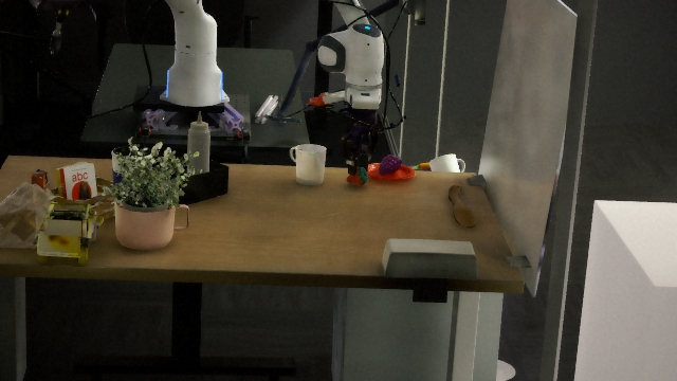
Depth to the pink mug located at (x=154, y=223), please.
2.97 m.
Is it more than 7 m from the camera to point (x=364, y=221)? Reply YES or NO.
NO.
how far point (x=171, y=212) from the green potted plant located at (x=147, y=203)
0.05 m.
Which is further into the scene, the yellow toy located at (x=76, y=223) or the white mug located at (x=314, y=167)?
The white mug.
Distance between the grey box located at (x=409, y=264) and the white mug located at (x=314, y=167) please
0.62 m.
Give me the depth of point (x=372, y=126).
3.34 m.
